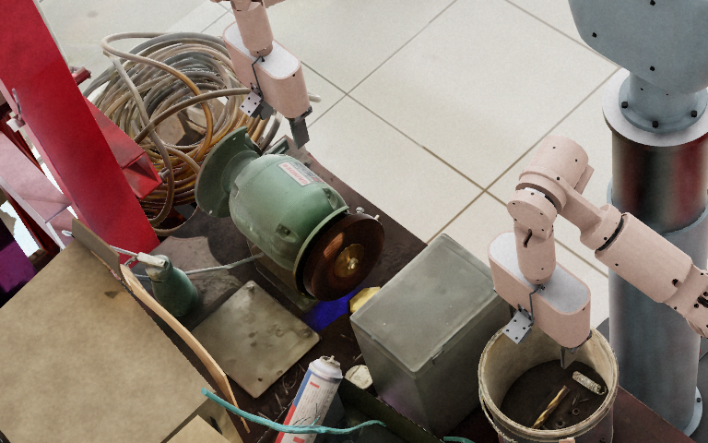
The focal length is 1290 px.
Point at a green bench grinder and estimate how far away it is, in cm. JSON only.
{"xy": [329, 242], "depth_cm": 200.1}
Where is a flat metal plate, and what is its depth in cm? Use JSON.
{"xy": [266, 329], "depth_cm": 216.1}
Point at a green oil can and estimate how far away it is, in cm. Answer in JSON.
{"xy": [181, 299], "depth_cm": 218.5}
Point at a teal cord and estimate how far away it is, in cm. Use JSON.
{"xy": [317, 430], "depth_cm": 187.3}
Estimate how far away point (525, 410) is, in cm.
195.0
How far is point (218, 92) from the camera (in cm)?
282.2
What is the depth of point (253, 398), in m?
2.09
